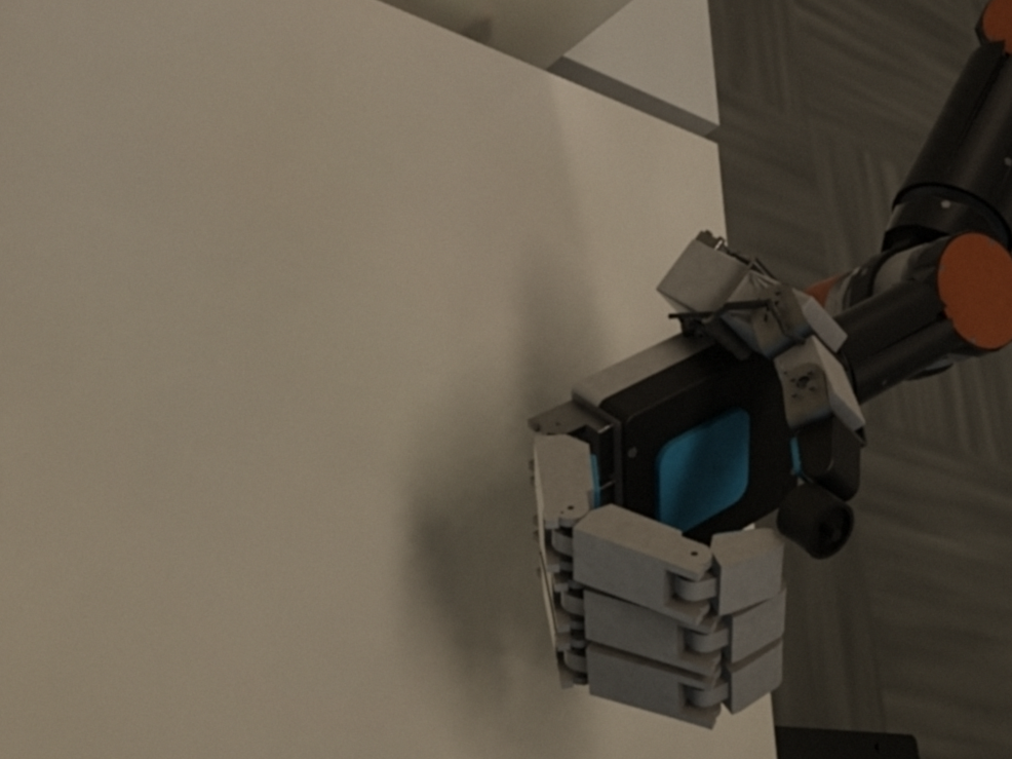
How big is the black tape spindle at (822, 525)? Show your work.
Physical size ≈ 3.1 cm
Edge pixels: (783, 499), (846, 542)
Apparent size = √((846 - 783)² + (542 - 499)²) = 76 px
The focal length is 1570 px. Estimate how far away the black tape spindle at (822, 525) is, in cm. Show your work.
Depth = focal length × physical size / apparent size = 1570 × 3.1 / 76 = 64.0 cm
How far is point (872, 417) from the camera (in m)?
2.325
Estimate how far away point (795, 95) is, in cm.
251.1
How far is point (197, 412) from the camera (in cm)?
73.0
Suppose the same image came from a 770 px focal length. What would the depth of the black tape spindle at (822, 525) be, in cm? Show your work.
Depth = focal length × physical size / apparent size = 770 × 3.1 / 76 = 31.4 cm
